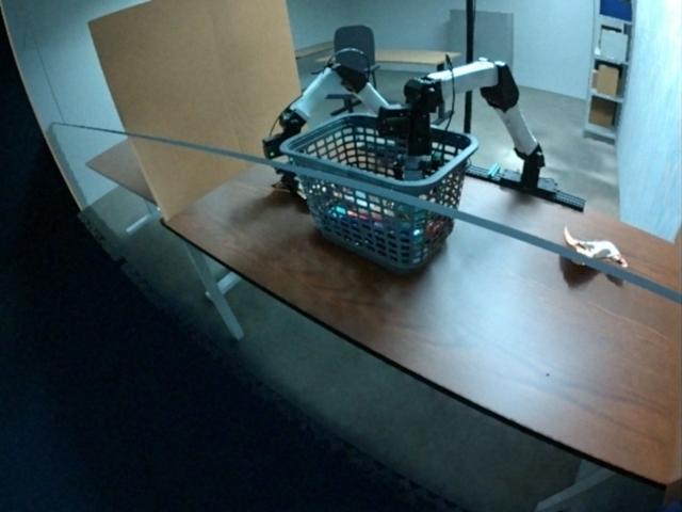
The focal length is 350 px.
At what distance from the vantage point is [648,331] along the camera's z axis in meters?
0.57

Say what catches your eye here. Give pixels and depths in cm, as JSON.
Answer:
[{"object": "blue grey plastic basket", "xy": [324, 130], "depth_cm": 92.1}]

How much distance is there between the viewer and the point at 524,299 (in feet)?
2.35

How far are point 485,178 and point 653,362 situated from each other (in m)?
0.80

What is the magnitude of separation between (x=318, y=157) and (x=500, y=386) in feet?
1.98

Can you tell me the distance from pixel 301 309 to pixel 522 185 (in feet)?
2.64

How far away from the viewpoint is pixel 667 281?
0.66 metres

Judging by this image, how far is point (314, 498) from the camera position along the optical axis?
1056 millimetres

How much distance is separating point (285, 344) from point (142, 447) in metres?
0.87

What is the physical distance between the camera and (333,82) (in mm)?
993

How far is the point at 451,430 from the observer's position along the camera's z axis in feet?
3.90

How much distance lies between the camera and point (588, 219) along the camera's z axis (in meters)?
0.89

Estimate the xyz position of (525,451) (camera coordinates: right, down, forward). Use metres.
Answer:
(0.705, 0.746, 1.052)

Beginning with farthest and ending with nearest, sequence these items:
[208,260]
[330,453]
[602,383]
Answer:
[208,260], [330,453], [602,383]

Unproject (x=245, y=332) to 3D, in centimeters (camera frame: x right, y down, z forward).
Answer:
(-48.8, 39.0, 170.6)

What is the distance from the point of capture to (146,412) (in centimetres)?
138.0

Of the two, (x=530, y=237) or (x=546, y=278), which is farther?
(x=546, y=278)

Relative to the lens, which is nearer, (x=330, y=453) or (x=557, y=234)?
(x=557, y=234)
